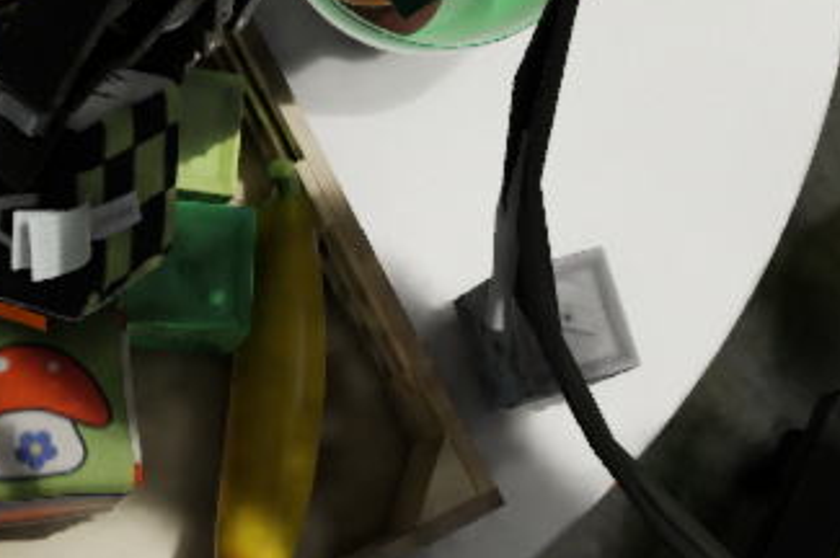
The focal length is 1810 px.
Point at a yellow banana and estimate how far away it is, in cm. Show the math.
Pixel: (264, 365)
Edge pixels: (233, 383), (325, 392)
Apparent span = sqrt((325 - 233)**2 + (392 - 383)**2) = 92 px
Real span ~ 4.0 cm
Depth = focal length * real span / apparent span = 1810 * 4.0 / 92 = 78.7 cm
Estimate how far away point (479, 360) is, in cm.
81.8
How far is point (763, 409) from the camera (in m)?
1.651
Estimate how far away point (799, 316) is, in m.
1.680
